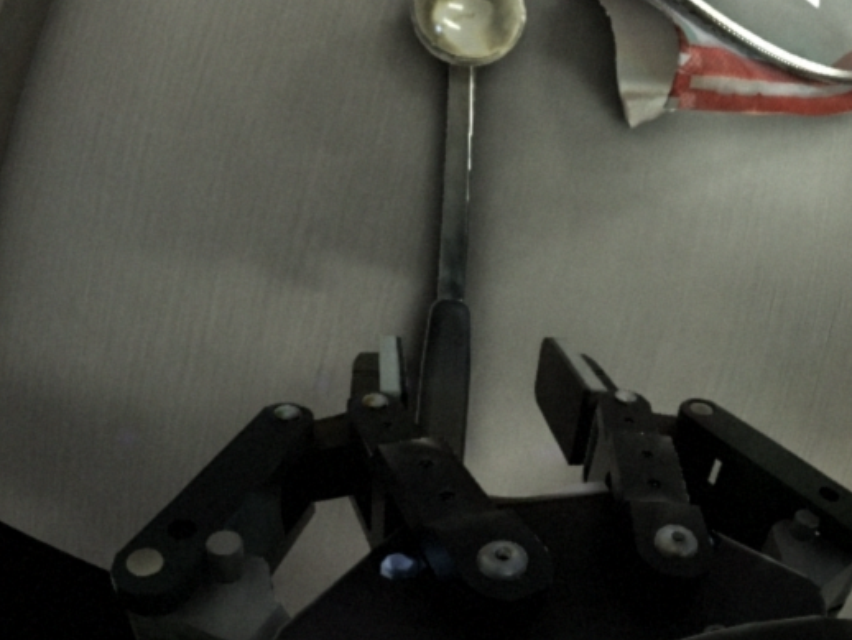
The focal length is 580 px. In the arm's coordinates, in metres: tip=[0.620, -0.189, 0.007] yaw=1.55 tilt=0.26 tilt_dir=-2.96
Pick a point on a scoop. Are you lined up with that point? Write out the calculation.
Scoop: at (466, 9)
Where the gripper would land: (457, 345)
Offset right in the image ≈ 0.002 m
Offset up in the image ≈ 0.130 m
Image right, in the arm's axes = (cos(yaw), sin(yaw)) = (cos(1.55), sin(1.55)) = (0.021, 1.000)
Image up, in the arm's axes = (-sin(yaw), cos(yaw)) = (-1.000, 0.021)
Move = offset right × image right + offset up × image up = 0.002 × (0.021, 1.000) + 0.130 × (-1.000, 0.021) = (-0.130, 0.005) m
Goal = tip + move = (0.620, -0.189) + (-0.130, 0.005) = (0.490, -0.184) m
Distance to move = √((-0.130)² + 0.005²) = 0.130 m
Lined up (within 0.02 m)? 0.130 ≥ 0.02, so no
